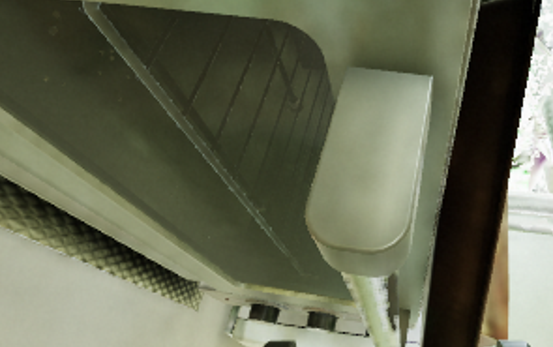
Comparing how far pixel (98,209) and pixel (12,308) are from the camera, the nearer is pixel (98,209).
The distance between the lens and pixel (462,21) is 7.0 cm.
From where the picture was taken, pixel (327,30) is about 8.6 cm away.
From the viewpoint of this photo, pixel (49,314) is 32.8 cm away.
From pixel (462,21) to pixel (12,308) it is 32.1 cm.
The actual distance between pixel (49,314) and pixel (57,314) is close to 0.6 cm.
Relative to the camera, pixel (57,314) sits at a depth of 33.3 cm.
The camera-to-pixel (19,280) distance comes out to 30.7 cm.
